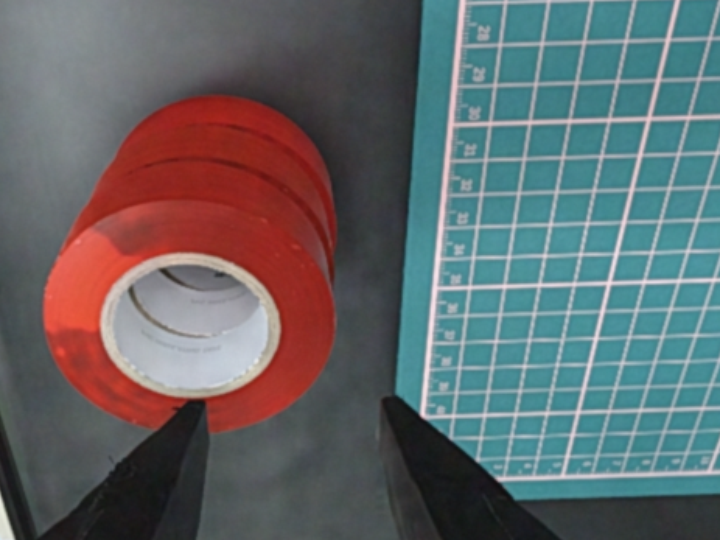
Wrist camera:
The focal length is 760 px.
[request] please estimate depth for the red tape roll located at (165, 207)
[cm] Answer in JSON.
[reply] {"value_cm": 13.9}
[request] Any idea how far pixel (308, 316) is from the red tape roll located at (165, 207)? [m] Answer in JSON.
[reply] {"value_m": 0.037}
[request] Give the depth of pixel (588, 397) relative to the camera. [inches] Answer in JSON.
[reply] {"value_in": 9.9}
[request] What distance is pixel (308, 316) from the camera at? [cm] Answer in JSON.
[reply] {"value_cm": 15.6}
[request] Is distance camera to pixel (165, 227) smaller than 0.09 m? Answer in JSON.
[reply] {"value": false}
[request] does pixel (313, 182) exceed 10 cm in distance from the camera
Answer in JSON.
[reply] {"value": true}
